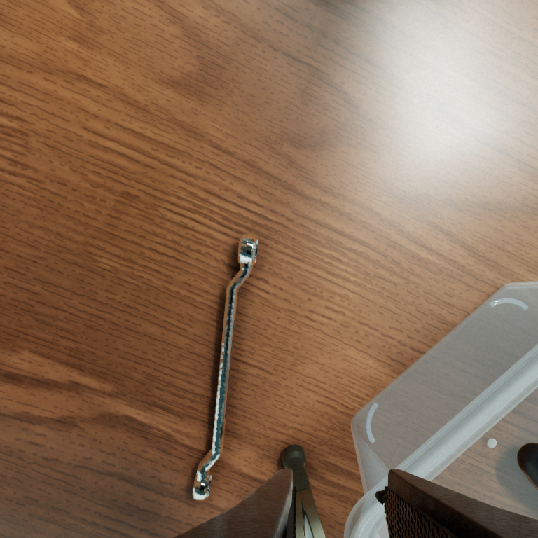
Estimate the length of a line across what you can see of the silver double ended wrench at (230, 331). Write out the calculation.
Real size ~ 16.1 cm
Edge pixels: (201, 501), (248, 234)
Size in pixels = sqrt((248 - 201)**2 + (501 - 234)**2) = 271 px
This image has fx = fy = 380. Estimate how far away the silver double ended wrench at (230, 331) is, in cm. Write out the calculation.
Distance from the camera = focal length * real size / size in pixels = 380 * 16.1 / 271 = 22.6 cm
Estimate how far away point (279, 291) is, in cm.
24.1
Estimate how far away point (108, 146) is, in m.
0.228
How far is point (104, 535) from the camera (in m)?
0.240
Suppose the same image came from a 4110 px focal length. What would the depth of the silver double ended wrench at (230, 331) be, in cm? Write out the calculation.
Distance from the camera = focal length * real size / size in pixels = 4110 * 16.1 / 271 = 244.2 cm
